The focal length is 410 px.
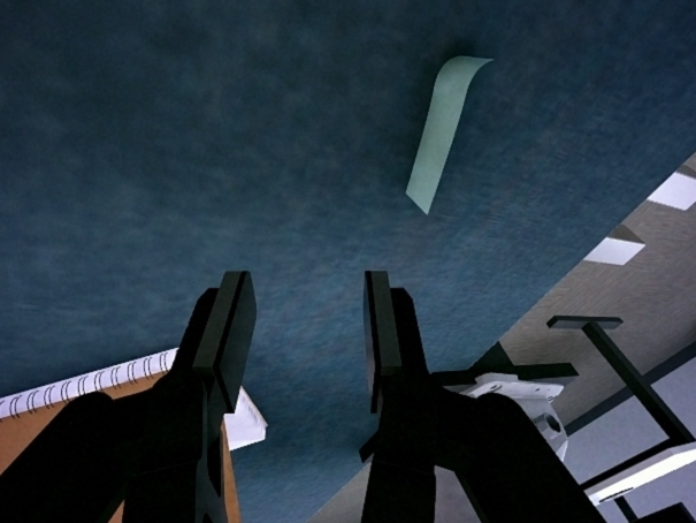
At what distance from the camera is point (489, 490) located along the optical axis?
9.6cm

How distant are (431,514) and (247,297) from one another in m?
0.079

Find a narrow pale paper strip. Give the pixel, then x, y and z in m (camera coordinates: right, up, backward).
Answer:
(443, 133), at (0.040, 0.054, -0.171)

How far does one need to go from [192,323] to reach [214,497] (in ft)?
0.148

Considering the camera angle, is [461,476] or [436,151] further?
[436,151]

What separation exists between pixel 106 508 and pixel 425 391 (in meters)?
0.077

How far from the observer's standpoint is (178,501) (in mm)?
71

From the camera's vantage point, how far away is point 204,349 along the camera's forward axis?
0.335 ft

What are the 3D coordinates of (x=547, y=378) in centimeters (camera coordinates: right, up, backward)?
(21.1, -12.4, -43.7)

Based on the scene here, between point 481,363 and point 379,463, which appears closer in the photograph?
point 379,463

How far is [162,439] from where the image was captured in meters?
0.084

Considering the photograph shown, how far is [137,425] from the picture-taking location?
0.091 meters

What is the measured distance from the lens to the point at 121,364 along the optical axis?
0.237 m

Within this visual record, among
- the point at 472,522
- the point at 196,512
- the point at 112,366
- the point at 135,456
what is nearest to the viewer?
the point at 196,512

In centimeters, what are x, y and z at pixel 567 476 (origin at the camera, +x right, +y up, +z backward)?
(4.2, -4.1, -8.0)

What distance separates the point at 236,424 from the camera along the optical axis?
12.33 inches

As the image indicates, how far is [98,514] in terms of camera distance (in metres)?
0.090
